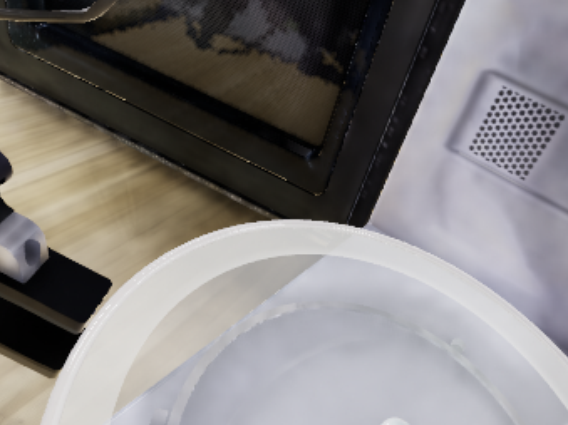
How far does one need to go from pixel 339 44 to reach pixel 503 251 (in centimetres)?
15.8

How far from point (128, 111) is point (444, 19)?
0.787ft

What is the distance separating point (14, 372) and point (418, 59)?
0.26 m

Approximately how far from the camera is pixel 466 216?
28.2 cm

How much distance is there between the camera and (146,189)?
1.229ft

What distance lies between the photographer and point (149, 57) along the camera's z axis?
374 mm

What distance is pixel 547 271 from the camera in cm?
26.3

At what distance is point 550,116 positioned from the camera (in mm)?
240

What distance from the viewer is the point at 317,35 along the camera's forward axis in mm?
310

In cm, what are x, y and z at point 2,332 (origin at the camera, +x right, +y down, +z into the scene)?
(-10.1, 4.4, 17.9)

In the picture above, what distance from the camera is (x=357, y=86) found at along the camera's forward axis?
29.7 centimetres

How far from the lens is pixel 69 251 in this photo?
0.30m

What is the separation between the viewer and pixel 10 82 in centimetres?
43.1

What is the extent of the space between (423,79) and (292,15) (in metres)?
0.09

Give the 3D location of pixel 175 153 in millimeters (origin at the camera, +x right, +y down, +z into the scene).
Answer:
(-82, -44, 385)

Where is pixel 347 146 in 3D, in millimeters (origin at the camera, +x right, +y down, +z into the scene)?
(42, -41, 316)
